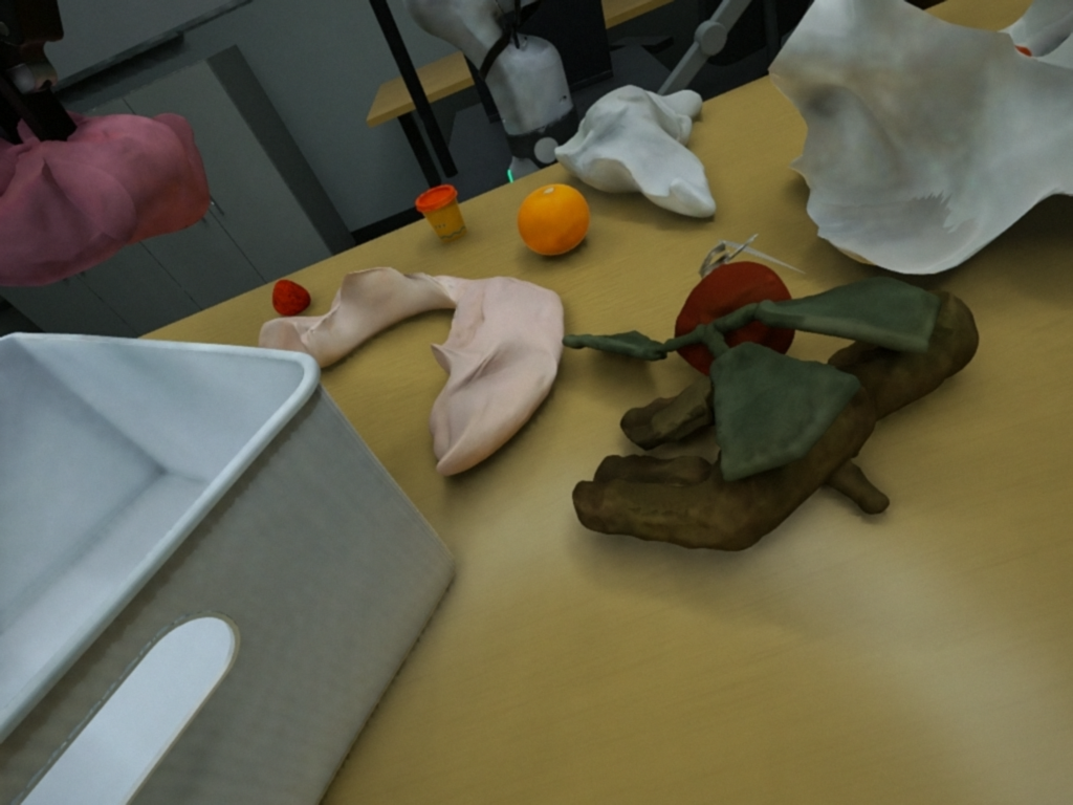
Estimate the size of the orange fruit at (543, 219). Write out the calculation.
Real size ≈ 7.2 cm
Endpoints: (517, 219), (589, 219)
Size in the image = 589 − 517 = 72 px
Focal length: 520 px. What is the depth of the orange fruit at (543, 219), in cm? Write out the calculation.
Distance from the camera = focal length × real size / size in the image = 520 × 7.2 / 72 = 52.0 cm
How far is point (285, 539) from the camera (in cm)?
20.3
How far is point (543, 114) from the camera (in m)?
0.758
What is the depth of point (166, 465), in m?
0.475
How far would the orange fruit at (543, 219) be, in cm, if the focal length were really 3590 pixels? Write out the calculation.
Distance from the camera = focal length × real size / size in the image = 3590 × 7.2 / 72 = 359.0 cm
